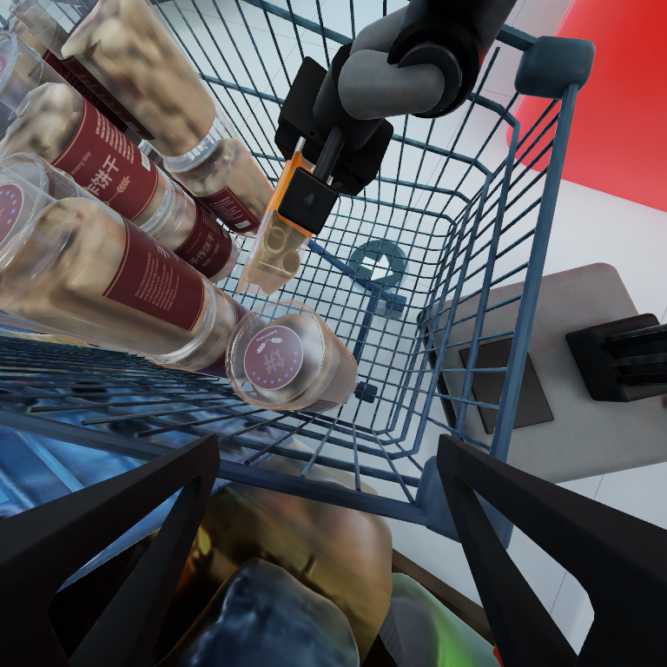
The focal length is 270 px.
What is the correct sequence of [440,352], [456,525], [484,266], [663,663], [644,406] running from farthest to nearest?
1. [644,406]
2. [440,352]
3. [484,266]
4. [456,525]
5. [663,663]

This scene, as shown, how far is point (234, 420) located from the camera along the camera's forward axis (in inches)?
23.17

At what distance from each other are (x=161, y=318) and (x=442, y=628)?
661 mm

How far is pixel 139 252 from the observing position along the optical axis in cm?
21.6

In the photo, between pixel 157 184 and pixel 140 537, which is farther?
pixel 157 184

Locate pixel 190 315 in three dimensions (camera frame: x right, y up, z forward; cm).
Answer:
(-14.0, 1.7, 26.9)

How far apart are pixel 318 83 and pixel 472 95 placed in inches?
5.67

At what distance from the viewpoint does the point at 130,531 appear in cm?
26.2

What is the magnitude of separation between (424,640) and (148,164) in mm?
794

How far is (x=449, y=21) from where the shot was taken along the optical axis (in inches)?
5.79

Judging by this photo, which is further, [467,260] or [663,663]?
[467,260]

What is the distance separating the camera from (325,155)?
232mm

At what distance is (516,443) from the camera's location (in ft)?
2.017

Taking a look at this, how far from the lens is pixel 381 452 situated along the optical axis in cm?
26.0

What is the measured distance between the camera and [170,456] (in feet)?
0.264

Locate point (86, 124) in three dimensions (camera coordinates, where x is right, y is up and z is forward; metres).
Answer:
(-0.246, 0.208, 0.273)

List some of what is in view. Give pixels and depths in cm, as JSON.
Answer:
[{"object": "jar", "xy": [103, 304], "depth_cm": 20.0}, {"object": "wire shopping cart", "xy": [564, 69], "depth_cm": 20.0}]

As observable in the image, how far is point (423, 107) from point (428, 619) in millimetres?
698
